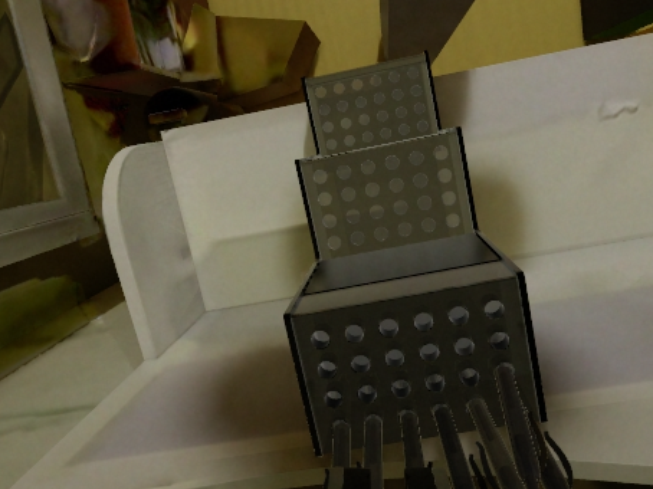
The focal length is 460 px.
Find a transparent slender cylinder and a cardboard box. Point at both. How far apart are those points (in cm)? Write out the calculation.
Transparent slender cylinder: pixel (340, 435), depth ≈ 27.0 cm
Cardboard box: pixel (282, 51), depth ≈ 122.5 cm
Offset across the image ≈ 58.2 cm
Depth offset = 122.5 − 27.0 = 95.5 cm
Distance = √(offset across the image² + depth offset²) = √(58.2² + 95.5²) = 111.8 cm
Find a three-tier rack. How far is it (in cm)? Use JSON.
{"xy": [437, 286], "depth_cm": 27.6}
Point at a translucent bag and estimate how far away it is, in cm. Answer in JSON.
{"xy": [62, 13], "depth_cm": 92.8}
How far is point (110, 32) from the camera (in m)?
0.990
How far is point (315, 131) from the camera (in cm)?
51.2
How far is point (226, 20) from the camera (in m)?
1.213
